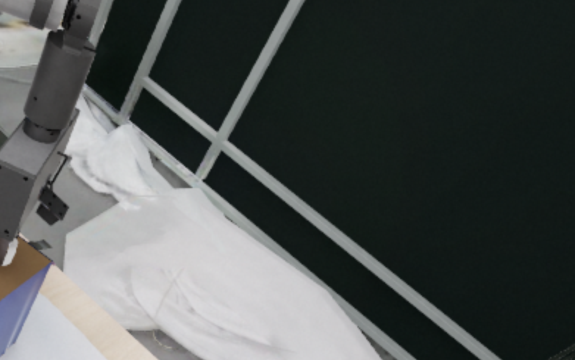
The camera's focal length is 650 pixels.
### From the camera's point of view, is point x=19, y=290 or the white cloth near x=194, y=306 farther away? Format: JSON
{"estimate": "white cloth near x=194, y=306"}

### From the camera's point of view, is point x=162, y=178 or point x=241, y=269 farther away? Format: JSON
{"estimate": "point x=162, y=178"}

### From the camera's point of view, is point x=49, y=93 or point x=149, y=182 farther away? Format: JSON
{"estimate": "point x=149, y=182"}

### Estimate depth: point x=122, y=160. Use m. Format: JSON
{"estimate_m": 2.39}

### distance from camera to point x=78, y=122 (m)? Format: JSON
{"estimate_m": 2.52}

